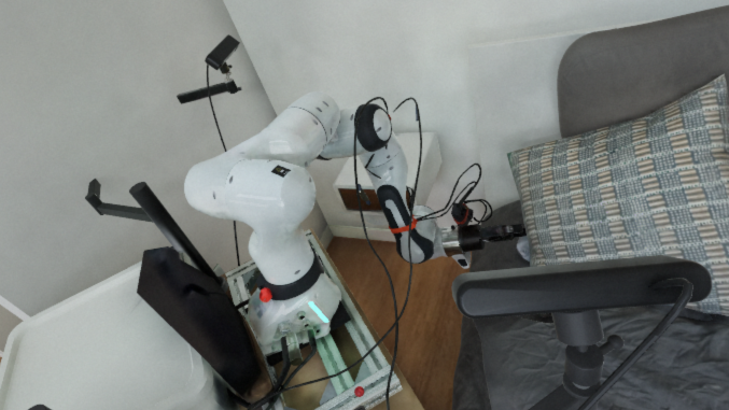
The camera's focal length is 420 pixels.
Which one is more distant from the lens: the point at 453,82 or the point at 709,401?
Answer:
the point at 453,82
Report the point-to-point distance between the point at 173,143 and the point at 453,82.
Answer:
roughly 939mm
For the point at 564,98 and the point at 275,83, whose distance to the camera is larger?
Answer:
the point at 275,83
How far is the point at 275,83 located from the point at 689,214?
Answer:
roughly 1393mm
